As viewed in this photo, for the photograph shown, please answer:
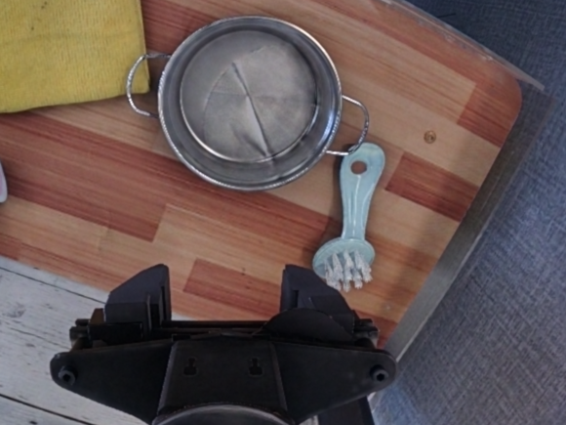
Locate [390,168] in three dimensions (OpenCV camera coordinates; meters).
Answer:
(0.069, -0.028, 0.319)

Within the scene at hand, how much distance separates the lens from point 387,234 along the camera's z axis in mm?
338

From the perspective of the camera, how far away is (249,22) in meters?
0.25

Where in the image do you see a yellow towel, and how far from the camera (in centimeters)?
(20, 15), 24.1 centimeters

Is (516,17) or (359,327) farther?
(516,17)

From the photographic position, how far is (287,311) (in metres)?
0.14

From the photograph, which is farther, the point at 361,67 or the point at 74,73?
the point at 361,67

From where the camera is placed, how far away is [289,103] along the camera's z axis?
29.3cm

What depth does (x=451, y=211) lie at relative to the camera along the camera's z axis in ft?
1.10

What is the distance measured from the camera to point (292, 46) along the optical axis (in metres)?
0.28

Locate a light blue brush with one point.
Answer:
(346, 257)

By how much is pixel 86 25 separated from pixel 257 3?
95mm

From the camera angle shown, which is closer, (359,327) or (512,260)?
(359,327)

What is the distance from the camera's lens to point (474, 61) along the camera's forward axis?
0.30 metres

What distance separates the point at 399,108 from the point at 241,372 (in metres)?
0.23

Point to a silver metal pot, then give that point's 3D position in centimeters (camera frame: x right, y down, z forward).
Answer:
(288, 91), at (0.4, -7.1, 29.1)

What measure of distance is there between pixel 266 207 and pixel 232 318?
0.289ft

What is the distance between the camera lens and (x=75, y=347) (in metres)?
0.14

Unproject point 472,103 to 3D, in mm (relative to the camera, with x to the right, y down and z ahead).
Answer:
(123, -71, 307)

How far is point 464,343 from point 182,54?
27.1 centimetres
